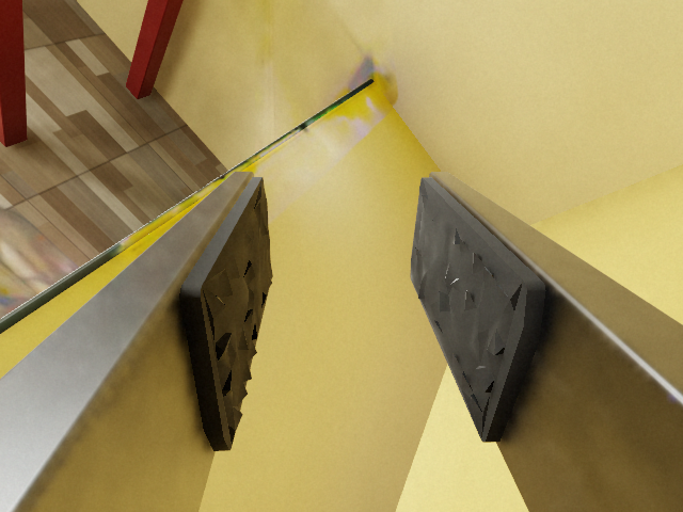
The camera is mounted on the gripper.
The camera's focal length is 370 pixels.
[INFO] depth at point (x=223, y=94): 1235 millimetres.
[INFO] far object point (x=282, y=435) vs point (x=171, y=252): Point (x=282, y=435).
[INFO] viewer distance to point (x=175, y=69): 1273 millimetres.
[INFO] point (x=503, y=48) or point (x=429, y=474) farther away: Point (x=503, y=48).
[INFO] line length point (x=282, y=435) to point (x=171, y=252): 530 millimetres.
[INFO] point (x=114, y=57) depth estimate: 1321 millimetres.
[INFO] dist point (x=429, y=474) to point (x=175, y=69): 1407 millimetres.
